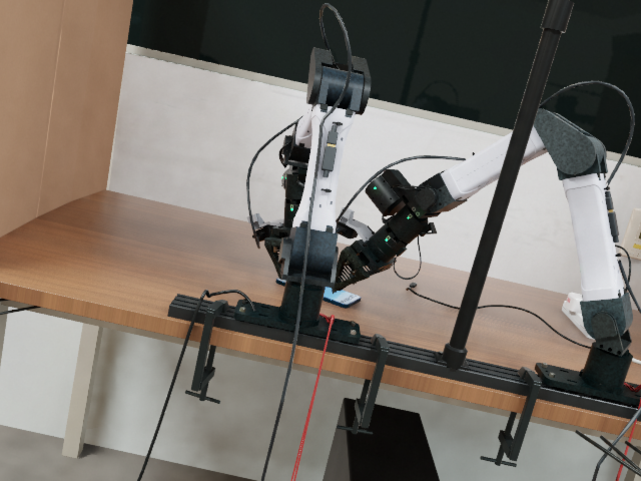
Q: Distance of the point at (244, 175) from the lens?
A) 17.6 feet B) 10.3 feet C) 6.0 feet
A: C)
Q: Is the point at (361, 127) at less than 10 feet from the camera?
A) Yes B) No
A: A)
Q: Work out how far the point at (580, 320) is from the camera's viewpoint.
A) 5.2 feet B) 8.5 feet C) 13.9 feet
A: A)
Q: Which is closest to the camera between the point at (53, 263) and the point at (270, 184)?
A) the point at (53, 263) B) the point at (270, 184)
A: A)
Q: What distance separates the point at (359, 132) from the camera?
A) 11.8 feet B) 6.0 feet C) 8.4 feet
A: B)
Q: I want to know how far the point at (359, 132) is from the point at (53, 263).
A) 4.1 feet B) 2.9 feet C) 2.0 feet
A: B)
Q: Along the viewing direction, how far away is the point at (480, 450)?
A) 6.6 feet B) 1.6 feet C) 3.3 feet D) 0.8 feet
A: A)
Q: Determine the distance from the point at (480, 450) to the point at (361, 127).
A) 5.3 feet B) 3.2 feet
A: B)
